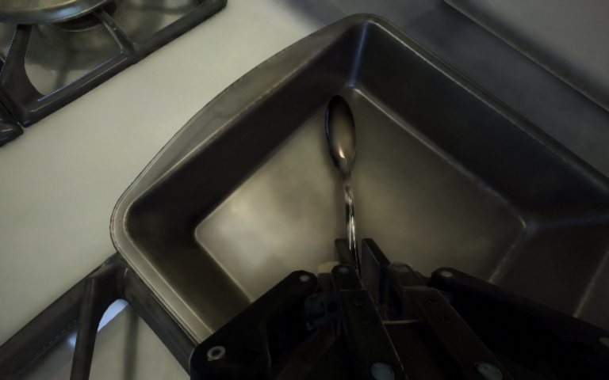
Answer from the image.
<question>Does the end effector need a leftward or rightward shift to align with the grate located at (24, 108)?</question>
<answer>left</answer>
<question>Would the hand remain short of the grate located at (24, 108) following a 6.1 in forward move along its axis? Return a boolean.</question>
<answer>false</answer>
